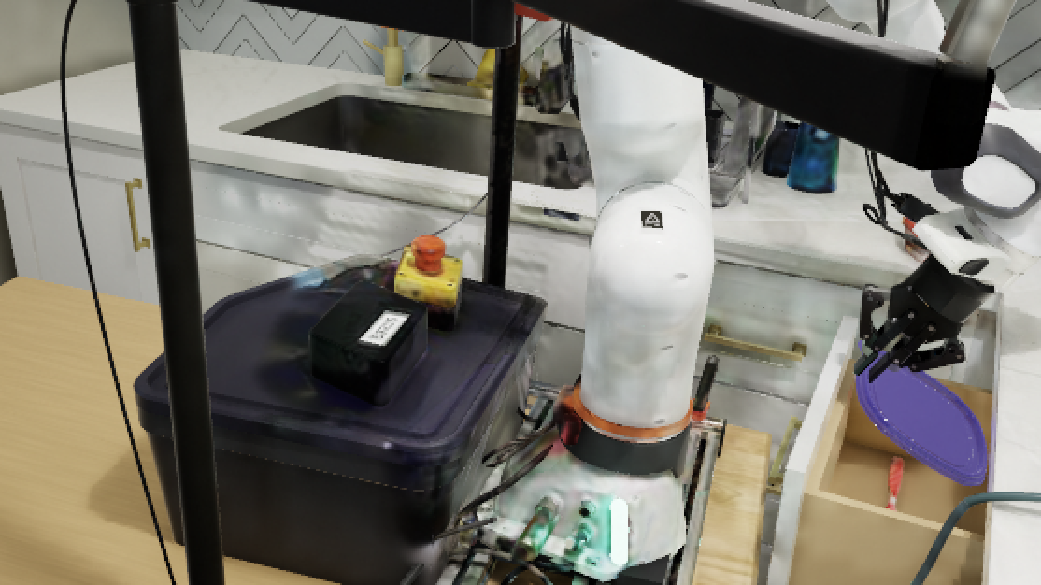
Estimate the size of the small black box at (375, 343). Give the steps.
Real size ≈ 10.9 cm
Endpoints: (321, 318), (416, 363)
Size in pixels = √((416 − 321)² + (363 − 318)²) = 105 px
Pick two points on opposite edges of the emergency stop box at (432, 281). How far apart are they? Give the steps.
Real size ≈ 7.7 cm
Endpoints: (396, 272), (461, 289)
Size in pixels = √((461 − 396)² + (289 − 272)²) = 67 px
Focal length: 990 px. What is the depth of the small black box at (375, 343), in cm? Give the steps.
Depth = focal length × real size / size in pixels = 990 × 10.9 / 105 = 102.8 cm
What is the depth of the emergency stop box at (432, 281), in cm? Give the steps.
Depth = focal length × real size / size in pixels = 990 × 7.7 / 67 = 113.8 cm
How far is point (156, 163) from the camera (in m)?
0.715
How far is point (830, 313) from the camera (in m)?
1.414
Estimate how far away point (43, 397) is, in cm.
131.8
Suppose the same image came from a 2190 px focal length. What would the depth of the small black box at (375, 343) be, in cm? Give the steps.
Depth = focal length × real size / size in pixels = 2190 × 10.9 / 105 = 227.3 cm
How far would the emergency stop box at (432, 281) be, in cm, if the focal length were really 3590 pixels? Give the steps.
Depth = focal length × real size / size in pixels = 3590 × 7.7 / 67 = 412.6 cm
